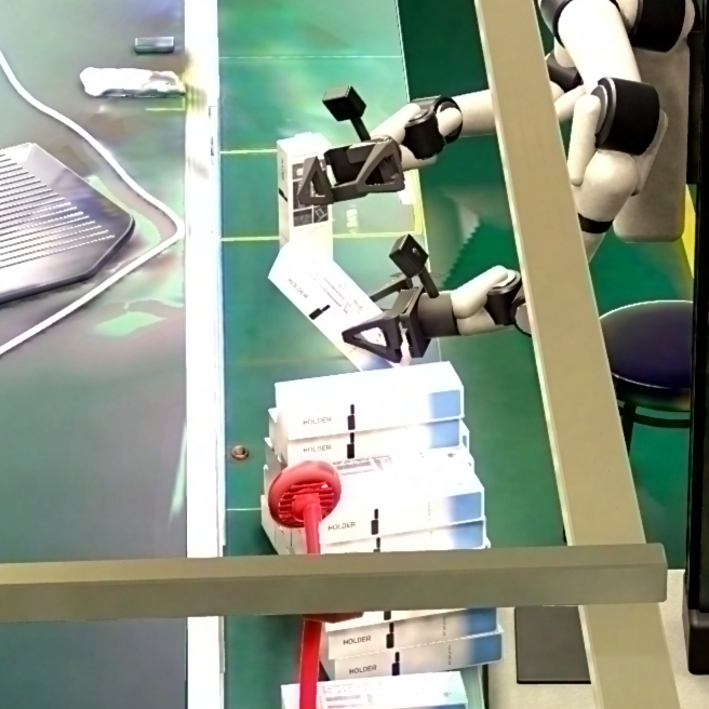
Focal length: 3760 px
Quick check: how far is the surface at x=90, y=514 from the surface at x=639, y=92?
approximately 0.92 m
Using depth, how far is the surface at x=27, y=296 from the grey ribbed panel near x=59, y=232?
approximately 0.15 m
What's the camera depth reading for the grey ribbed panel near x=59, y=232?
approximately 4.56 m
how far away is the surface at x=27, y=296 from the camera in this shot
approximately 4.44 m
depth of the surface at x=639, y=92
approximately 4.46 m
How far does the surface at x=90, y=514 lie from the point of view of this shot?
approximately 3.98 m
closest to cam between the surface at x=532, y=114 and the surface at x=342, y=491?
the surface at x=532, y=114
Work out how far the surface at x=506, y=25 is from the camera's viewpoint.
approximately 3.35 m
